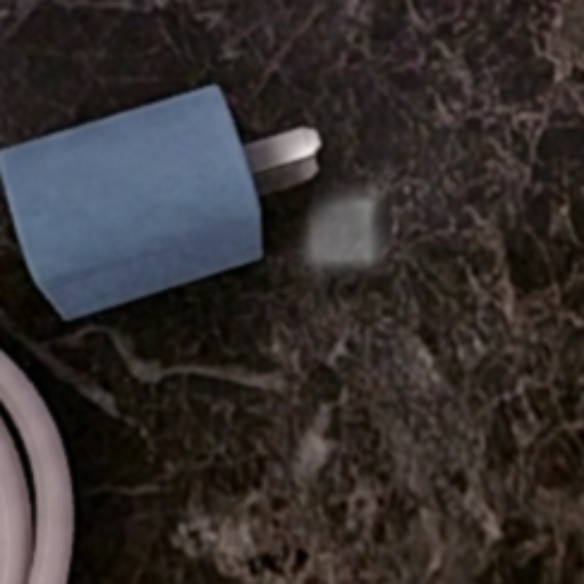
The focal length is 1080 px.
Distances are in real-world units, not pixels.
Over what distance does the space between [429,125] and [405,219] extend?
23 mm

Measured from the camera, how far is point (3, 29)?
242mm

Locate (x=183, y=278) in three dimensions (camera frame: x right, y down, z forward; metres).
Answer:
(-0.022, -0.003, 0.216)

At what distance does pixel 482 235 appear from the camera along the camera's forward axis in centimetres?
23.1

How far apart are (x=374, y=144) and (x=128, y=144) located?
0.067m

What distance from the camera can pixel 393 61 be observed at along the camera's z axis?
0.793 ft

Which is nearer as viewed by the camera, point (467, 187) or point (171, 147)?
point (171, 147)

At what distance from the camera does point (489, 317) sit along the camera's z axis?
0.744ft

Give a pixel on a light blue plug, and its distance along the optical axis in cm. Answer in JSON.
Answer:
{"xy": [113, 187], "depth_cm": 18.7}

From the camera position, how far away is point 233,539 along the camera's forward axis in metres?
0.214

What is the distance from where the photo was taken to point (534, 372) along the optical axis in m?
0.224

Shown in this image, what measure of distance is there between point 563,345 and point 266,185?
69mm

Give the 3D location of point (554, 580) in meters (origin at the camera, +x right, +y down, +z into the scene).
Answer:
(0.050, 0.055, 0.214)

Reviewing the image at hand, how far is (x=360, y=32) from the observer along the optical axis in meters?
0.243

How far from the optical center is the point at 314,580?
21.3 centimetres

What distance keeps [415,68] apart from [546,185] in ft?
0.128

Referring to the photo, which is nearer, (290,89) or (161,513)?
(161,513)

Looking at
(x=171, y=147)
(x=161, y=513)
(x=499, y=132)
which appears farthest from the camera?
(x=499, y=132)
